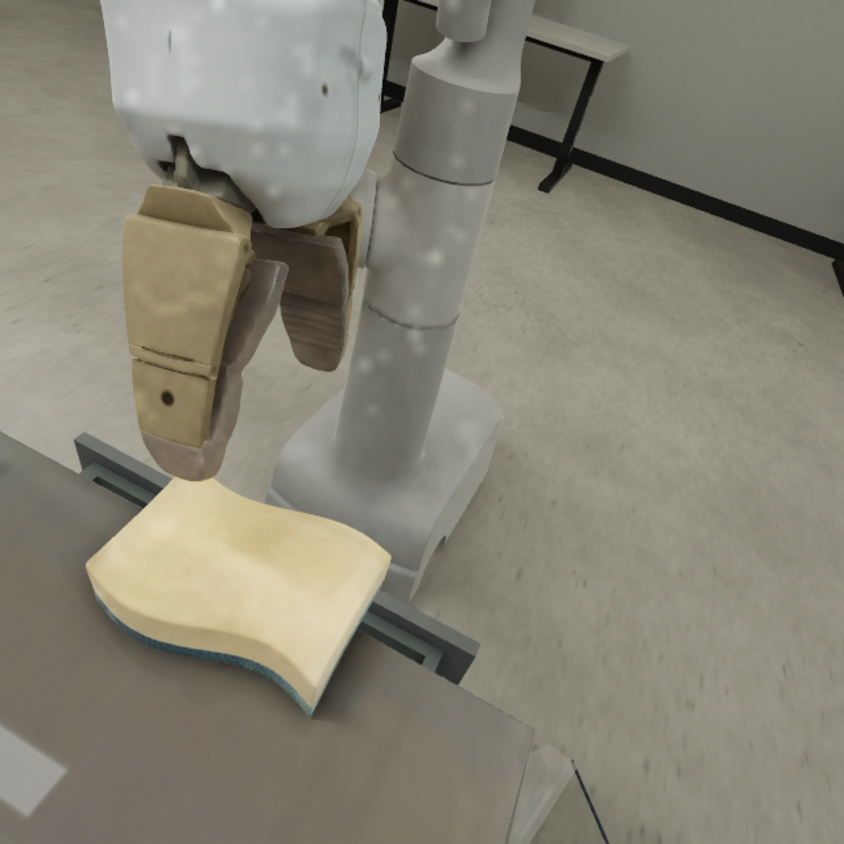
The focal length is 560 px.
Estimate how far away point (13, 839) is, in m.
0.186
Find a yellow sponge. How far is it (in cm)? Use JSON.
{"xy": [228, 607], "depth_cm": 22.7}
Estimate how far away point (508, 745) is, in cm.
24.1
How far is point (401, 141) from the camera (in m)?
0.698
